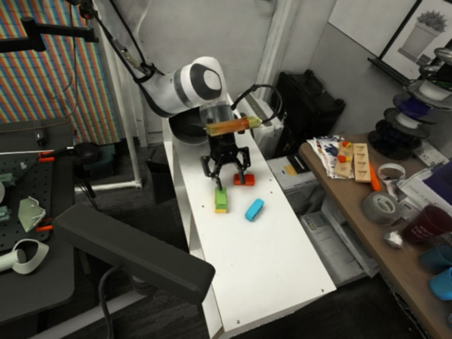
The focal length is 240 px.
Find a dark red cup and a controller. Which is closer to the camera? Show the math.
Dark red cup: at (419, 226), depth ≈ 75.1 cm
Controller: at (19, 257), depth ≈ 51.3 cm
Compare the depths: 51.3 < 75.1
Closer to the camera: controller
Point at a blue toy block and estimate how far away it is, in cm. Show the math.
Pixel: (255, 208)
Opposite edges: (246, 219), (261, 200)
Apparent span = √((261 − 246)² + (219 − 200)²) = 24 px
True span ≈ 7.0 cm
Distance = focal length × true span / apparent span = 240 × 7.0 / 24 = 70.0 cm
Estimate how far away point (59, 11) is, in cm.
105.7
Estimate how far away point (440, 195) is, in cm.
76.8
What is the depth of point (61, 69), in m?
1.21
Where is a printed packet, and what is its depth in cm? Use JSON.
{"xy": [325, 145], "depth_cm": 106.9}
